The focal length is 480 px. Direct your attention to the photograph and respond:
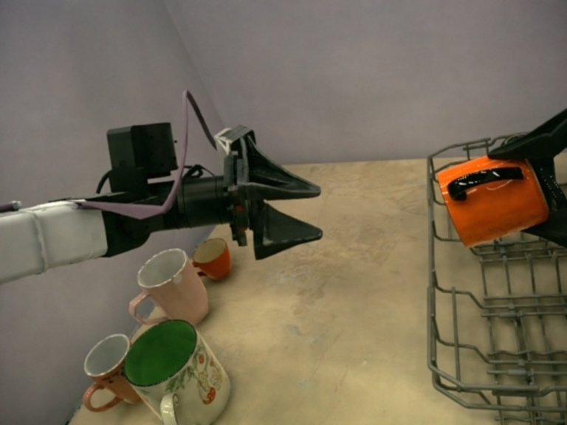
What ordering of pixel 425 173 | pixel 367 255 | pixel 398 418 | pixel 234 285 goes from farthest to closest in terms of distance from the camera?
1. pixel 425 173
2. pixel 234 285
3. pixel 367 255
4. pixel 398 418

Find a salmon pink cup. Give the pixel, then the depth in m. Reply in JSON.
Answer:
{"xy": [100, 364], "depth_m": 0.692}

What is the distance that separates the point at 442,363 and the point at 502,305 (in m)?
0.117

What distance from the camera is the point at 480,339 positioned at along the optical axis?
0.595 m

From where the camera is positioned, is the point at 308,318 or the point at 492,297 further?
the point at 308,318

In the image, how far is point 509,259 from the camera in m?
0.665

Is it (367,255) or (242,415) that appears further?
(367,255)

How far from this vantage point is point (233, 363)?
2.280ft

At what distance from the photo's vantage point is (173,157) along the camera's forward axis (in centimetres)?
53.3

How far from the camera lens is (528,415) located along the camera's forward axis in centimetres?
50.7

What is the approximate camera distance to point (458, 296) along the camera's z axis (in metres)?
0.656

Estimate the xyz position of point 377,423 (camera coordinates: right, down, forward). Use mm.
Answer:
(110, 247, 554)

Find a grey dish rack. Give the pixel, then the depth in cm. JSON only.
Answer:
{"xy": [434, 330], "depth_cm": 54.0}

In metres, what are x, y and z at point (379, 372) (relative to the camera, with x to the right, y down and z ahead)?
(0.123, 0.204, 0.605)

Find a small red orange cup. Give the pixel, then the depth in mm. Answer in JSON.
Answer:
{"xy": [215, 261], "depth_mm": 815}

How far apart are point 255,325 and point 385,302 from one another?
20.4 cm

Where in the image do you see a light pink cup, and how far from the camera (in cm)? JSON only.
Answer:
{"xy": [184, 296], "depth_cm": 73.5}

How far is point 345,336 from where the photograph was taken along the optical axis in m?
0.666

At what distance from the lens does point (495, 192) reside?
0.467m

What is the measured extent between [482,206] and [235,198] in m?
0.249

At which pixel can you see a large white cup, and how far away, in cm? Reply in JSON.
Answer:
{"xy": [172, 381], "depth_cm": 56.7}

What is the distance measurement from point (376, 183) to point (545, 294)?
38.9 cm
